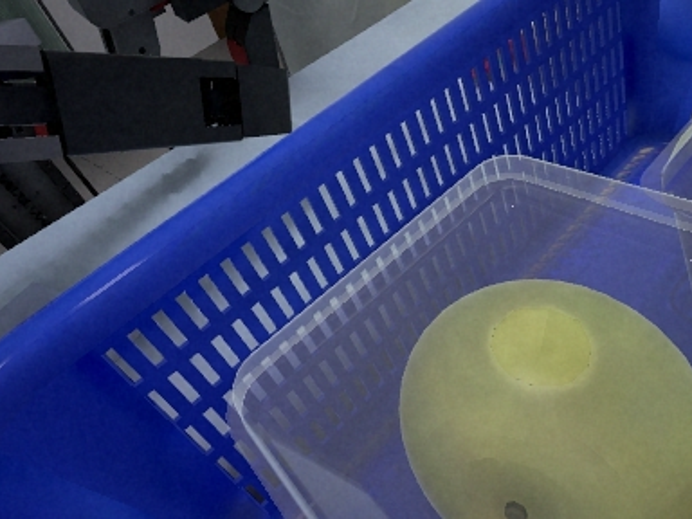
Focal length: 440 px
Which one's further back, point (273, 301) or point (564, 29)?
point (564, 29)

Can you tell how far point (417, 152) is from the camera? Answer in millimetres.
154

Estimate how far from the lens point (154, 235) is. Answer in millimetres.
114

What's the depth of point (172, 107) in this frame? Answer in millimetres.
204

